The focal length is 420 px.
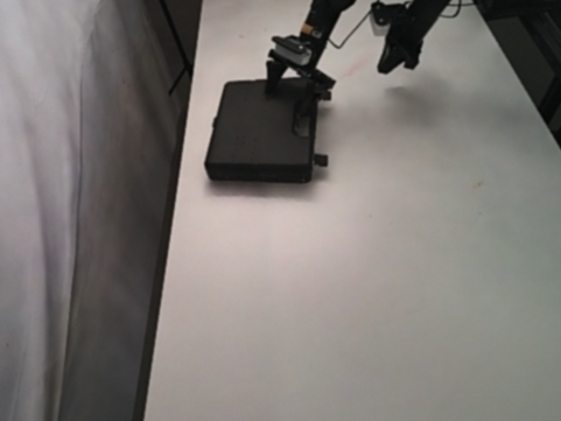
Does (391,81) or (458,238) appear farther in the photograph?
(391,81)

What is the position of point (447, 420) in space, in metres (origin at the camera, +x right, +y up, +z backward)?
(0.197, -0.266, -0.660)

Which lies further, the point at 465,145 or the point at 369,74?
the point at 369,74

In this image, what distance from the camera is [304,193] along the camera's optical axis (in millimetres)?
871

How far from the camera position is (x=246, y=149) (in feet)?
2.847

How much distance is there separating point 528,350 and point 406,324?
144mm

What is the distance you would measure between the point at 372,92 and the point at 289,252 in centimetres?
43.7

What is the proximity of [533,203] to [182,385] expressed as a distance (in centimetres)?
64.0

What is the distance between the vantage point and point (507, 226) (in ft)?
2.667

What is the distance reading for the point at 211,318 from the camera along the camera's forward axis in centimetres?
73.7

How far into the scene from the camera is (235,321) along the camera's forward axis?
73.5 centimetres

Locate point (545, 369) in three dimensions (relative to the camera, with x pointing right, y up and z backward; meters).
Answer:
(0.322, -0.199, -0.695)

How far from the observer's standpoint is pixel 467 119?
0.946 metres

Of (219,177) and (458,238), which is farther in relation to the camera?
(219,177)

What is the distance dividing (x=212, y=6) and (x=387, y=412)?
46.02 inches

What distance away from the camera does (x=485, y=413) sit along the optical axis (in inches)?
26.20

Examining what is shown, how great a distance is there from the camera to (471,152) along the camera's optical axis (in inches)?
35.48
